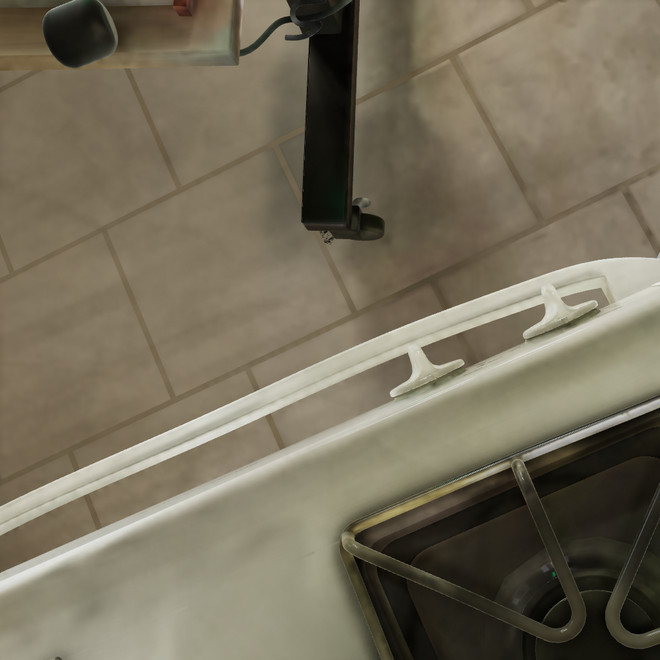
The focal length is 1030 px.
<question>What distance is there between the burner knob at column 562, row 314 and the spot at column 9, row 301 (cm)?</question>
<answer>122.3cm.</answer>
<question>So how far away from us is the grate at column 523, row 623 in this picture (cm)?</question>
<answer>51.9cm.</answer>
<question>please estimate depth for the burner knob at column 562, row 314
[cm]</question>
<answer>62.0cm.</answer>
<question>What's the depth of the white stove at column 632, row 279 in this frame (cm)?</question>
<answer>69.8cm.</answer>
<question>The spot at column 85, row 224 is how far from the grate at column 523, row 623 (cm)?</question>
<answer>127.3cm.</answer>
